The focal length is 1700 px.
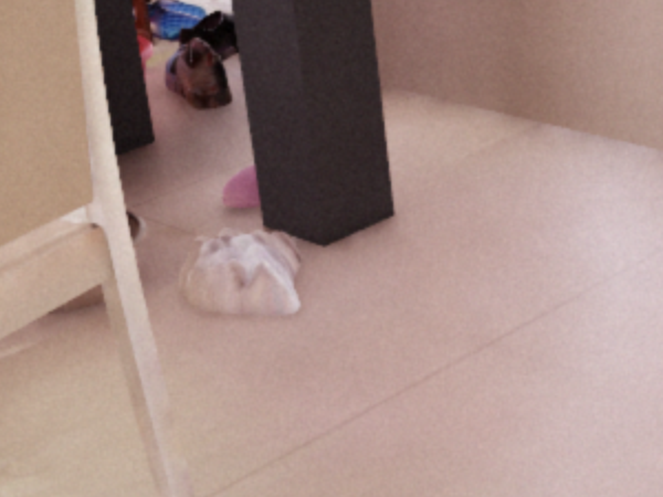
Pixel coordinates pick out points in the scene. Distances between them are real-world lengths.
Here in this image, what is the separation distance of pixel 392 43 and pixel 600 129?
0.493 metres

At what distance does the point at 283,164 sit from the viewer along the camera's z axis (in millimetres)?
2477

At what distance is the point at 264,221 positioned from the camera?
2567 mm

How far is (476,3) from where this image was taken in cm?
288.2

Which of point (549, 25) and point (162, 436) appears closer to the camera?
point (162, 436)

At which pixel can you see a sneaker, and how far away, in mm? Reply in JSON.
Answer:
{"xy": [206, 73], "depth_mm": 3101}

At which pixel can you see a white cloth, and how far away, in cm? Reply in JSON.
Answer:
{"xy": [230, 268], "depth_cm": 230.5}

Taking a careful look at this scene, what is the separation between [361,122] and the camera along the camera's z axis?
2464 mm

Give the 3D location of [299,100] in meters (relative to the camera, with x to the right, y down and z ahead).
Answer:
(-0.045, -0.208, 2.395)

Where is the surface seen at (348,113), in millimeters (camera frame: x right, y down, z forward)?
(24, -193, 2443)

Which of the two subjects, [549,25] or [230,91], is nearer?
[549,25]

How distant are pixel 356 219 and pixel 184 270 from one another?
27.6 centimetres

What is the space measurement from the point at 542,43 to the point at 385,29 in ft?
1.274

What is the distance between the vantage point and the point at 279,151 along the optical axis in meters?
2.474

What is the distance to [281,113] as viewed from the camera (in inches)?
95.97

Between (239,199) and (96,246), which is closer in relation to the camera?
(96,246)

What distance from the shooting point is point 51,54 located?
1408 mm

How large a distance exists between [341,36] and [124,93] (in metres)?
0.640

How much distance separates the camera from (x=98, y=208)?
4.975ft
